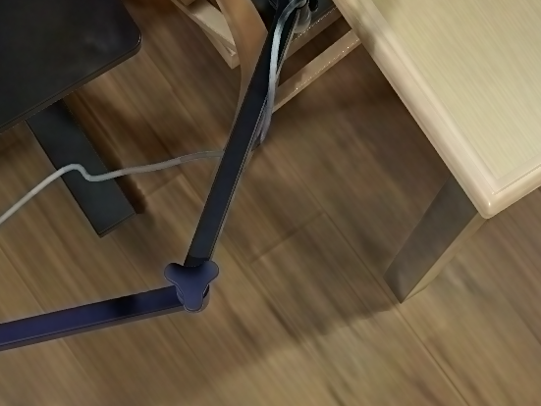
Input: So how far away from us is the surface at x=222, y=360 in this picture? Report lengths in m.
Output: About 2.09 m.
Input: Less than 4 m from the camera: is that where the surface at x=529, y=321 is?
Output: Yes.
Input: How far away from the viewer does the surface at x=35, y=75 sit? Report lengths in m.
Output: About 1.29 m.
